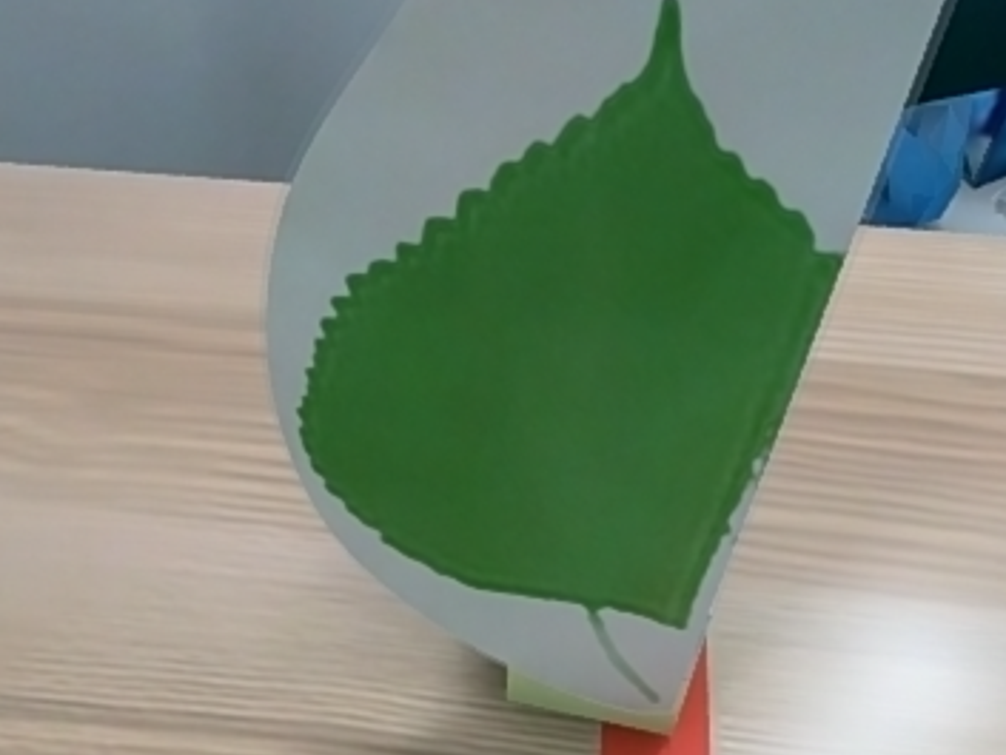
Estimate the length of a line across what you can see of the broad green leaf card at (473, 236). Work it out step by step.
True span ≈ 6.0 cm
Edge pixels: (290, 165), (811, 368)
Span in the image = √((811 - 290)² + (368 - 165)²) = 559 px
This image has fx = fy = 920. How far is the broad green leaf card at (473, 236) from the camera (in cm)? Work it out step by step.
Distance = focal length × true span / span in the image = 920 × 6.0 / 559 = 9.9 cm
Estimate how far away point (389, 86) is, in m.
0.09
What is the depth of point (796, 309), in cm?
9.4
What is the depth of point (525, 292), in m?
0.10
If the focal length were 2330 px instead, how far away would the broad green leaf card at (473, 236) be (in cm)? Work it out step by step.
Distance = focal length × true span / span in the image = 2330 × 6.0 / 559 = 25.0 cm
